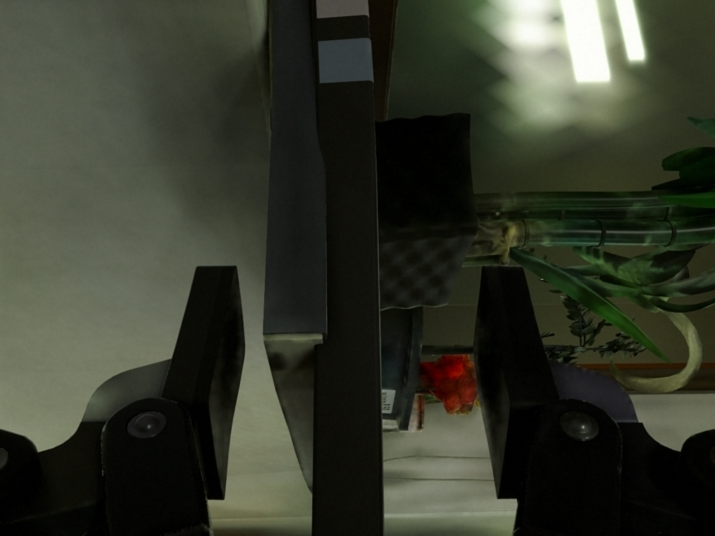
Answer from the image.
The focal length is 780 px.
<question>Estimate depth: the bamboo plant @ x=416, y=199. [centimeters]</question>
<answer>33.2 centimeters</answer>
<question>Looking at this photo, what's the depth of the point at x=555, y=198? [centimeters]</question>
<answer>36.4 centimeters</answer>
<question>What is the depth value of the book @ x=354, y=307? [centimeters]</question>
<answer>12.2 centimeters</answer>
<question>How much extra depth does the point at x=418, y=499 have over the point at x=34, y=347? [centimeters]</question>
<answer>55.6 centimeters</answer>
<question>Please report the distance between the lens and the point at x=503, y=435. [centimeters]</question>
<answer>11.8 centimeters</answer>
